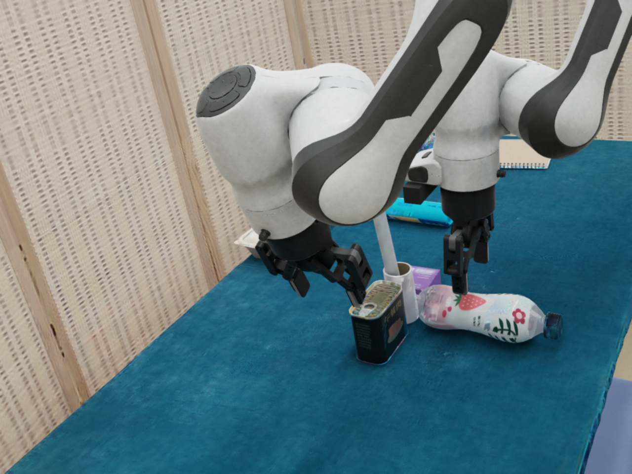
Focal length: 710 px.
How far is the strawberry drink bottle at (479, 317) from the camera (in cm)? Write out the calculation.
Real span: about 5.8 cm
Edge pixels: (477, 332), (483, 293)
Span in the image = sqrt((483 - 477)^2 + (332 - 293)^2) = 39 px
Depth = focal length * real span / span in the image = 710 * 5.8 / 39 = 105.6 cm
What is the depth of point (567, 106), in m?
0.840
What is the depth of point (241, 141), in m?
0.679
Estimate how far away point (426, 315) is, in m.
1.095
